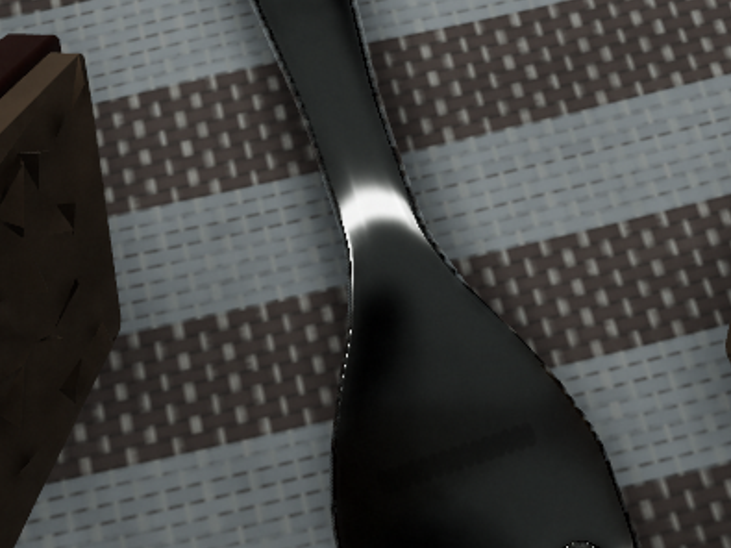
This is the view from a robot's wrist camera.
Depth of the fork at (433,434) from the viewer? The depth is 8 cm.
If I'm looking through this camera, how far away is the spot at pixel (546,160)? 9 cm.
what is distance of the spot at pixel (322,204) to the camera Approximately 9 cm.
